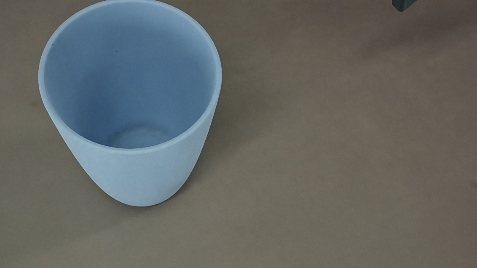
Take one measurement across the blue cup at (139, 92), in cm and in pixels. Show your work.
Real size ≈ 9.0 cm
Edge pixels: (83, 8), (191, 170)
Size in the image = √((191 - 83)² + (170 - 8)²) = 195 px
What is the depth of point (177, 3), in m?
0.387
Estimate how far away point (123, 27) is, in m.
0.267
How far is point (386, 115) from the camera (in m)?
0.368
